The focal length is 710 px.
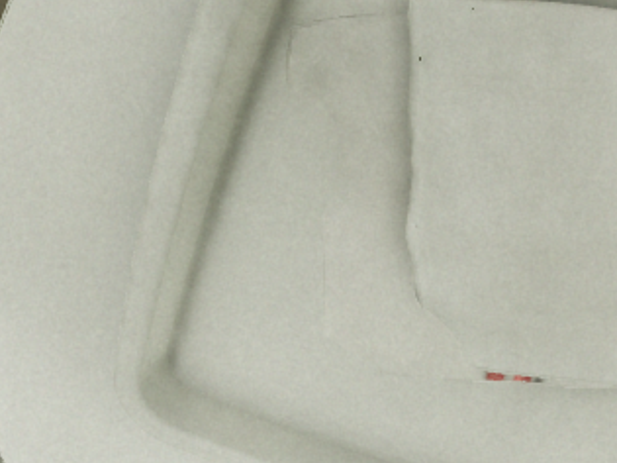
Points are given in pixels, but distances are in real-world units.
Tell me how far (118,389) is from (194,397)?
3.5cm

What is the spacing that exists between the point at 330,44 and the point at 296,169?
0.147 ft

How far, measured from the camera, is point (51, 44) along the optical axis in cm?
23.8

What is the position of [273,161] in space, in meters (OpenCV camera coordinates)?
(-0.012, -0.023, 0.235)

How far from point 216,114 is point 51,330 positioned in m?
0.15

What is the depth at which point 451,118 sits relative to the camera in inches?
8.09

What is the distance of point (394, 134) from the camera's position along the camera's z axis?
0.723 feet

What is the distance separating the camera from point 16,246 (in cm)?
28.9

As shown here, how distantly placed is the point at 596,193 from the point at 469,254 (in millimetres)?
47

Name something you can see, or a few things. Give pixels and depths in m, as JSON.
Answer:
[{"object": "white towel", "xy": [551, 248], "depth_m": 0.216}]

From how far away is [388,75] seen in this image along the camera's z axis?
0.21 m

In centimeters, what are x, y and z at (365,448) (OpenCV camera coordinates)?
(2.2, 9.3, 29.4)

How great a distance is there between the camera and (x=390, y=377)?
0.895ft

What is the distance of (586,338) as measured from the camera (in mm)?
237

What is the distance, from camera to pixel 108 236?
0.27 meters
